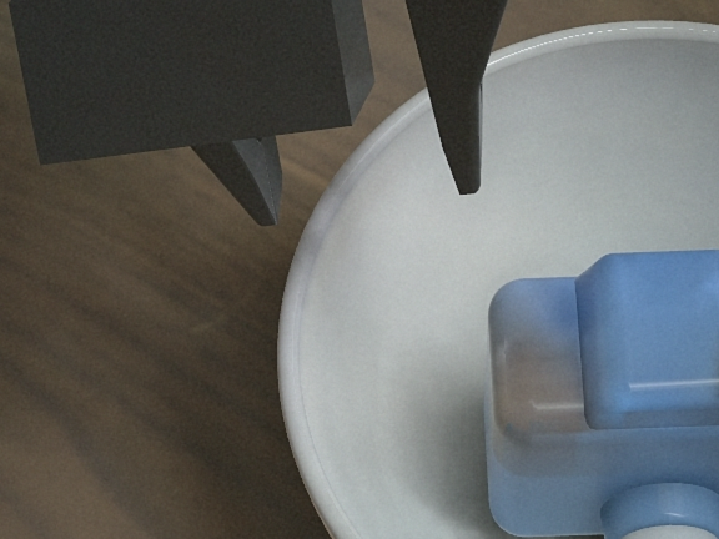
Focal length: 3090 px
Question: Measure the straight-line distance from pixel x=654, y=203 to pixel x=547, y=127.
[A] 0.081m
[B] 0.048m
[C] 0.029m
[D] 0.017m
Answer: C

Question: From where this photo was taken, how far away is pixel x=659, y=270?
[A] 2.057m
[B] 0.563m
[C] 3.935m
[D] 1.076m
Answer: B

Question: Find the distance between pixel x=493, y=490 and the camera.
[A] 0.589m
[B] 0.144m
[C] 0.368m
[D] 0.230m
Answer: A

Question: Between pixel x=23, y=384 and pixel x=493, y=490, how far is it?
[A] 0.029m
[B] 0.015m
[C] 0.107m
[D] 0.056m
Answer: C

